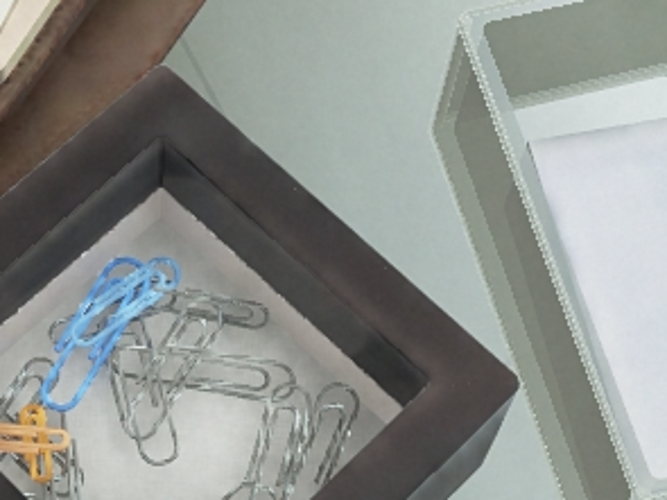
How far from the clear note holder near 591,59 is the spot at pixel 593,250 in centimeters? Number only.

4.6

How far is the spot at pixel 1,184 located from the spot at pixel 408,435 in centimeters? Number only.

9.7

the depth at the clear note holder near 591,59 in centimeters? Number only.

35.5

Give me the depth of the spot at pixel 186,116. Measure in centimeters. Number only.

31.7

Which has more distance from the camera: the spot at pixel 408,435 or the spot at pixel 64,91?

spot at pixel 64,91

